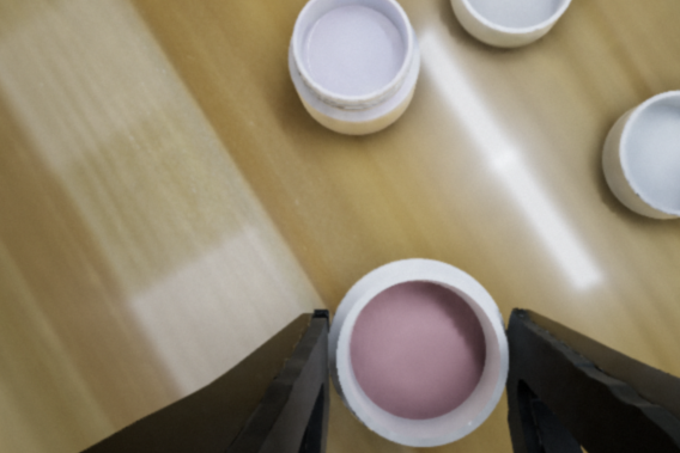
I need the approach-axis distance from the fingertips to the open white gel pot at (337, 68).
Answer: 2.1 in
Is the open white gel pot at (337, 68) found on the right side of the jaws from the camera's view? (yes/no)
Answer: no
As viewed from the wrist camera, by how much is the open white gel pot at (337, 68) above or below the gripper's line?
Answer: up by 1.7 in
